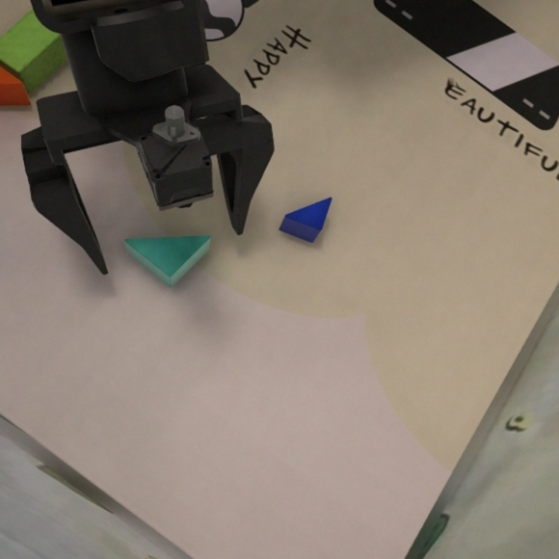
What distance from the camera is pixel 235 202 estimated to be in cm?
36.9

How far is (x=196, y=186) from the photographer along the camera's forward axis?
251 millimetres

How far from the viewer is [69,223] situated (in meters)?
0.317

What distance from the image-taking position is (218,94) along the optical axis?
0.315 meters

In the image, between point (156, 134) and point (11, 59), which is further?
point (11, 59)

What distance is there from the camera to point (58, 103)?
1.064 feet

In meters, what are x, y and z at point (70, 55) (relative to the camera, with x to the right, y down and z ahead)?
(-0.102, -0.110, 0.289)

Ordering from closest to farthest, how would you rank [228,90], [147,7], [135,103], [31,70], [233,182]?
[147,7] → [135,103] → [228,90] → [233,182] → [31,70]

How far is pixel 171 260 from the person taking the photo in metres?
0.381

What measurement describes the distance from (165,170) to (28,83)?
9.42 inches

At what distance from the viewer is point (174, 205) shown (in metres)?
0.256

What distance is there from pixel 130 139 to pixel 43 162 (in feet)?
0.247

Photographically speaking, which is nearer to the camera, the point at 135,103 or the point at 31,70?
the point at 135,103

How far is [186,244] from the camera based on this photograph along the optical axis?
38.5 cm

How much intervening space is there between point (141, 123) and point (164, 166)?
58mm

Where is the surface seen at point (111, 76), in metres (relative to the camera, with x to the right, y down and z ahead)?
(-0.082, -0.098, 0.285)

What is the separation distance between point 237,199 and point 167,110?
0.130 m
